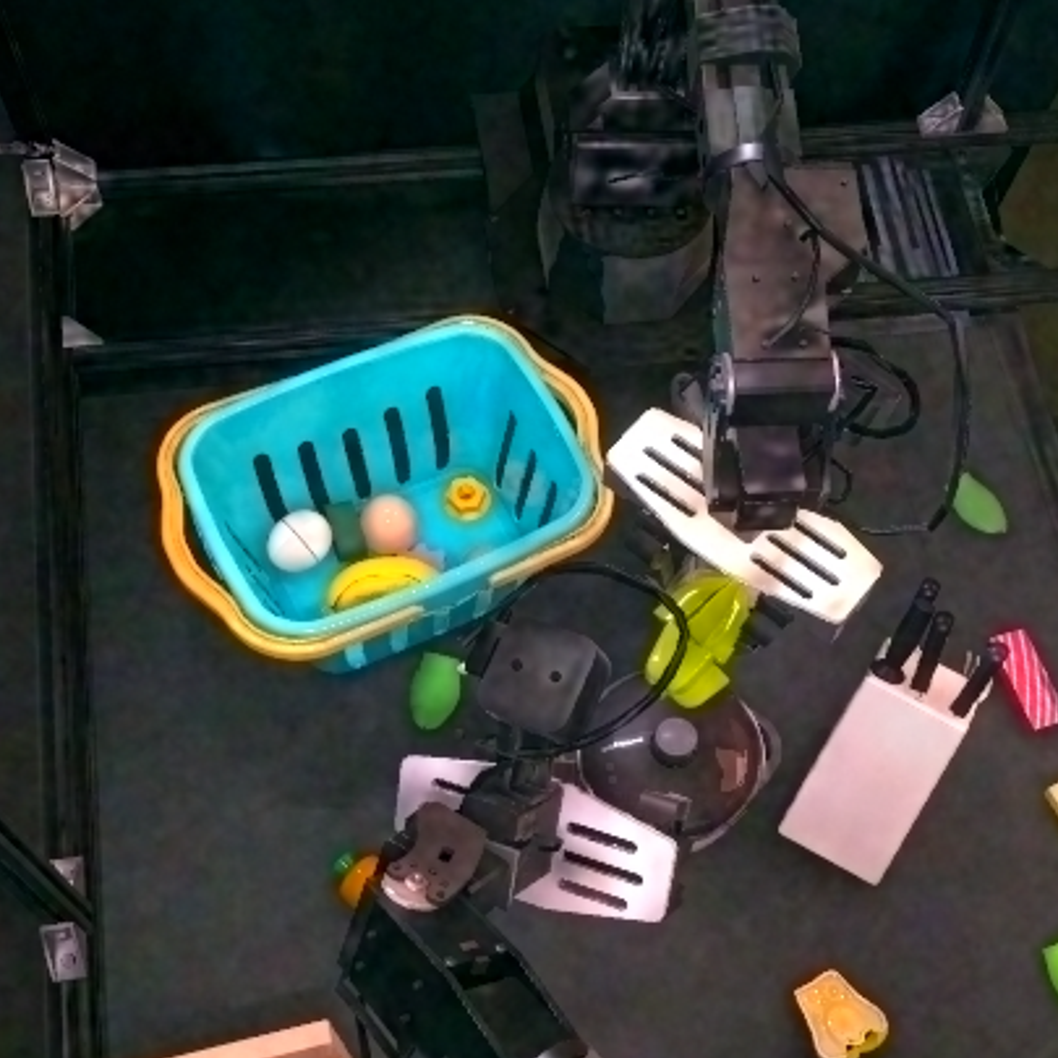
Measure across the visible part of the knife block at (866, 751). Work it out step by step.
True span ≈ 7.3 cm
Opposite edges: (831, 731), (932, 789)
Apparent span = √((932 - 831)² + (789 - 731)²) = 116 px
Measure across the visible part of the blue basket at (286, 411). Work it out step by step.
True span ≈ 28.8 cm
Opposite edges: (175, 574), (598, 423)
Apparent span = √((598 - 175)² + (574 - 423)²) = 449 px
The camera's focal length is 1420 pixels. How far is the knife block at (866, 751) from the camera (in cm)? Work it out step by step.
Depth = focal length · true span / apparent span = 1420 · 7.3 / 116 = 89.4 cm
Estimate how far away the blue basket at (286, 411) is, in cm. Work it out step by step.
Depth = focal length · true span / apparent span = 1420 · 28.8 / 449 = 91.1 cm
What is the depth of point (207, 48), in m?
1.053
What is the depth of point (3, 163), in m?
1.021
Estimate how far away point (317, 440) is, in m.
0.968
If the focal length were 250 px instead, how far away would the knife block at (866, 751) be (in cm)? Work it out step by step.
Depth = focal length · true span / apparent span = 250 · 7.3 / 116 = 15.7 cm
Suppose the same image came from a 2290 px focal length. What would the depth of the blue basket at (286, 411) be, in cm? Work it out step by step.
Depth = focal length · true span / apparent span = 2290 · 28.8 / 449 = 146.9 cm
